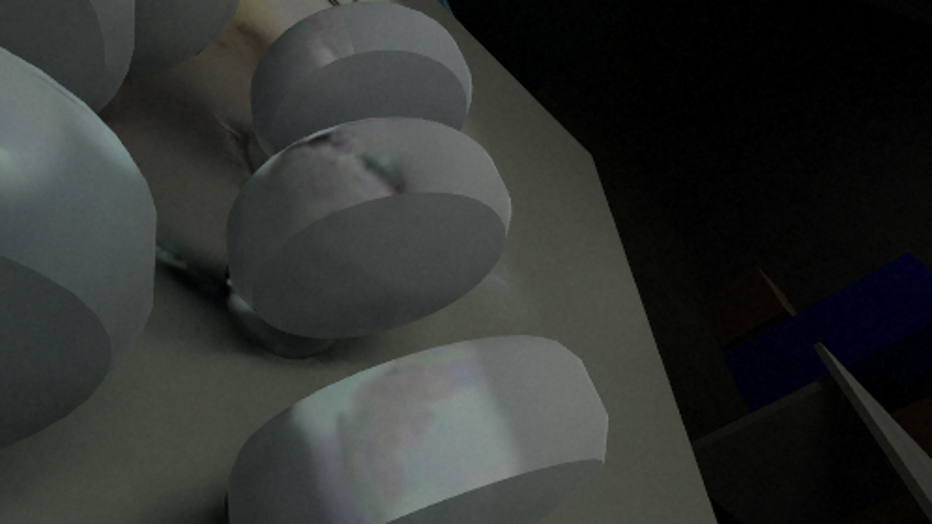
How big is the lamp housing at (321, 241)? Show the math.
Actual size: about 12.3 cm
Edges: (224, 275), (501, 180)
Size in the image = sqrt((501 - 224)^2 + (275 - 180)^2) = 293 px
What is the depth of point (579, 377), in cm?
18.3
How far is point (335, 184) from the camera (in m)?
0.21
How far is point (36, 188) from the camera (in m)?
0.10
